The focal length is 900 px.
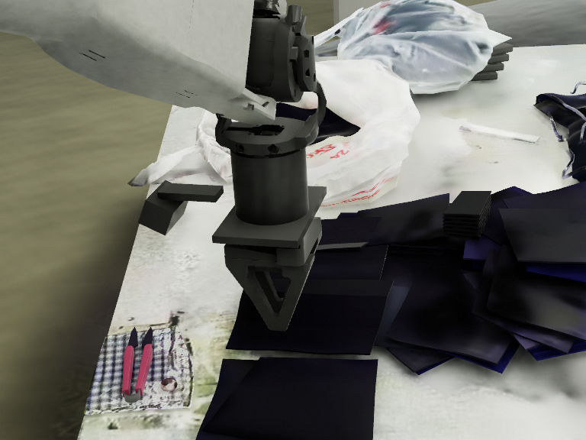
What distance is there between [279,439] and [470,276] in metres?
0.24

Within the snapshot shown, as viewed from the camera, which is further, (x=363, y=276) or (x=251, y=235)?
(x=363, y=276)

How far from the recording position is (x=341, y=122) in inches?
46.97

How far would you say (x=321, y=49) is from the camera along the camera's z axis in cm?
220.2

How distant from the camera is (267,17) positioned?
2.096 ft

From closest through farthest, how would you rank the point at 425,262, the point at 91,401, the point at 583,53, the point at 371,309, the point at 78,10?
the point at 78,10 → the point at 91,401 → the point at 371,309 → the point at 425,262 → the point at 583,53

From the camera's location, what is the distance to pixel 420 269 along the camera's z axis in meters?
0.84

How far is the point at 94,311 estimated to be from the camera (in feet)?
7.78

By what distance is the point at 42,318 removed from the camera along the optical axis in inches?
92.58

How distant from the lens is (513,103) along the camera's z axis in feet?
4.44

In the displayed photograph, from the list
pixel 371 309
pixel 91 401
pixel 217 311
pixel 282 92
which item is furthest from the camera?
pixel 217 311

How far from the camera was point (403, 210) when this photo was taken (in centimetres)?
97.7

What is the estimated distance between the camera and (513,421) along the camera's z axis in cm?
65.6

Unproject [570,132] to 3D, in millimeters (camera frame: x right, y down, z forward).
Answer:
(358, -113, 1156)

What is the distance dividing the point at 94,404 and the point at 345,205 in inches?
16.81

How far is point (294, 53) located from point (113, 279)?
2000 mm

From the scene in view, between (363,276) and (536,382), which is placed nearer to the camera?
(536,382)

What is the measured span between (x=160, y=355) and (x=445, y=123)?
2.205ft

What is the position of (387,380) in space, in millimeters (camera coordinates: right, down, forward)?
(75, 127, 711)

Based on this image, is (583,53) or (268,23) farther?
(583,53)

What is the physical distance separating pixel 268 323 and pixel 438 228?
265 mm

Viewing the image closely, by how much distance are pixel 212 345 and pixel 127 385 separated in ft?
0.31

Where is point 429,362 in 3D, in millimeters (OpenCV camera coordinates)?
(109, 114, 716)
